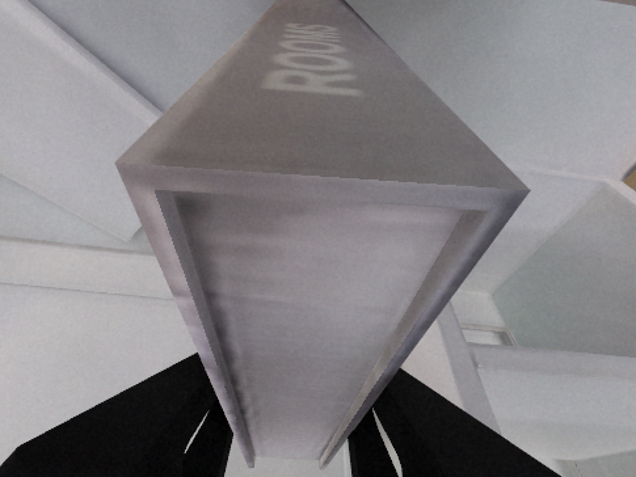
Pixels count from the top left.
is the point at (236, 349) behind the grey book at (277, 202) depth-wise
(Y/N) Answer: Y
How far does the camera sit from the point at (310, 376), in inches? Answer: Roughly 2.6in.
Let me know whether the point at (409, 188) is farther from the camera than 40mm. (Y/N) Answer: N
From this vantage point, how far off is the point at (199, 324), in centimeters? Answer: Its depth is about 4.3cm.
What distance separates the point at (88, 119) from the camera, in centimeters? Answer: It's 29.2cm away.
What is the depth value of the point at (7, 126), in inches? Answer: Roughly 11.6in from the viewpoint.
